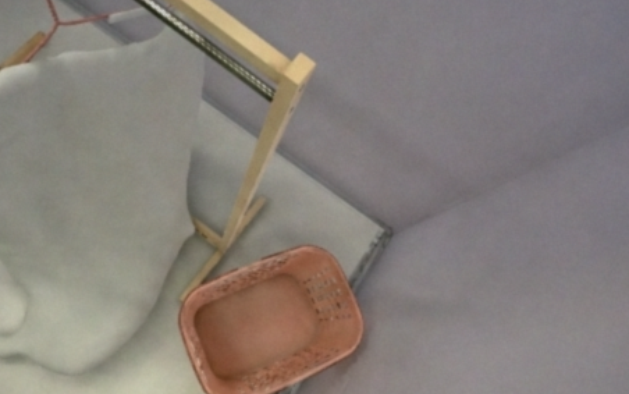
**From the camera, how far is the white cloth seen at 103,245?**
26.2 inches

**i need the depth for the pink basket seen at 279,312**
32.5 inches

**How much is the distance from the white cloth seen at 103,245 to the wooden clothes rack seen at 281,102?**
20.6 inches

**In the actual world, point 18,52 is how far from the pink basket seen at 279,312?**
30.7 inches

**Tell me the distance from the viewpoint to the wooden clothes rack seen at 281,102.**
12.1 inches

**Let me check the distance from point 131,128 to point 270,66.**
12.9 inches

